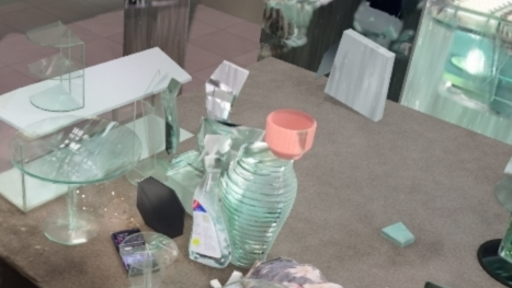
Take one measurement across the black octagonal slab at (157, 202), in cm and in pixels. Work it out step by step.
Real span ≈ 15.1 cm
Opposite edges: (145, 178), (175, 237)
Apparent span = √((175 - 145)² + (237 - 178)²) = 66 px
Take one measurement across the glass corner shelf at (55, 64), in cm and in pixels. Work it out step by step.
Real span ≈ 22.3 cm
Opposite edges: (55, 21), (55, 111)
Apparent span = 111 - 21 = 90 px
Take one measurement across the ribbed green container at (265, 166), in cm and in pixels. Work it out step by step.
Real span ≈ 35.7 cm
Opposite edges: (235, 264), (283, 109)
Apparent span = √((283 - 235)² + (264 - 109)²) = 162 px
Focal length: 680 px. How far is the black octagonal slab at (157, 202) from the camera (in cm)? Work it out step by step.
Depth = focal length × real span / apparent span = 680 × 15.1 / 66 = 155.6 cm
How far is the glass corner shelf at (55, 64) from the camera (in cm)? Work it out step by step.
Depth = focal length × real span / apparent span = 680 × 22.3 / 90 = 168.5 cm
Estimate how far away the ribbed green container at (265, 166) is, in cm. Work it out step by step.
Depth = focal length × real span / apparent span = 680 × 35.7 / 162 = 149.9 cm
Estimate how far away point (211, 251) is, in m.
1.489
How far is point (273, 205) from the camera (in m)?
1.392
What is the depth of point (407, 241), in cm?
161.5
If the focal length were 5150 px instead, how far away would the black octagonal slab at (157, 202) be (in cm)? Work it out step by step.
Depth = focal length × real span / apparent span = 5150 × 15.1 / 66 = 1178.3 cm
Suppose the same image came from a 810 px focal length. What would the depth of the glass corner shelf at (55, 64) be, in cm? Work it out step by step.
Depth = focal length × real span / apparent span = 810 × 22.3 / 90 = 200.7 cm
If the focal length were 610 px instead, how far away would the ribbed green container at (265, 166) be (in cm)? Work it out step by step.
Depth = focal length × real span / apparent span = 610 × 35.7 / 162 = 134.4 cm
